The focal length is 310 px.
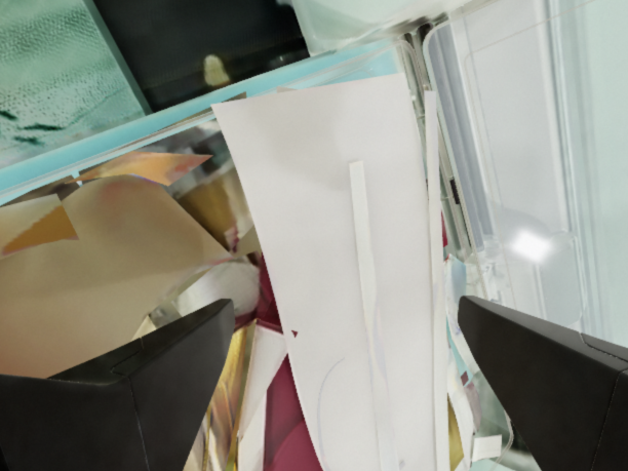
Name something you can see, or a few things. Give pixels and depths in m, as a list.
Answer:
- long white paper strip [436, 234]: 0.187 m
- thin white paper strip [376, 331]: 0.172 m
- large white paper sheet [279, 145]: 0.134 m

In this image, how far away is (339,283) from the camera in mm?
157

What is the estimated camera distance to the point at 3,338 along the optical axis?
9.8cm

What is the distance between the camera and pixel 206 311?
3.61 inches

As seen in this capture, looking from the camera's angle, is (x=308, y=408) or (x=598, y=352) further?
(x=308, y=408)

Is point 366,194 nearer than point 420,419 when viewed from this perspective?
Yes

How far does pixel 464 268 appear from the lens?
213 mm

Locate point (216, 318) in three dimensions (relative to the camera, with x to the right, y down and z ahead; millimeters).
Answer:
(-28, 24, 90)

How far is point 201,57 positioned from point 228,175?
0.329 ft

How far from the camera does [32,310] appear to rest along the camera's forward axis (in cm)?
10.0

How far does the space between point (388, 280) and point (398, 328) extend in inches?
1.25

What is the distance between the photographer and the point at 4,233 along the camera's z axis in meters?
0.095

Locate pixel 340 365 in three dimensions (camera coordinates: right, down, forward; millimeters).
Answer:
(14, 68, 163)

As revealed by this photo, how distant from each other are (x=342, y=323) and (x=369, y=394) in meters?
0.051

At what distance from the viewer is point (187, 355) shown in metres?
0.075

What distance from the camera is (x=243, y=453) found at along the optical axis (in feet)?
0.481

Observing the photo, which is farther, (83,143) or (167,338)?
(83,143)

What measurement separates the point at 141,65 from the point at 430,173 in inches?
6.79
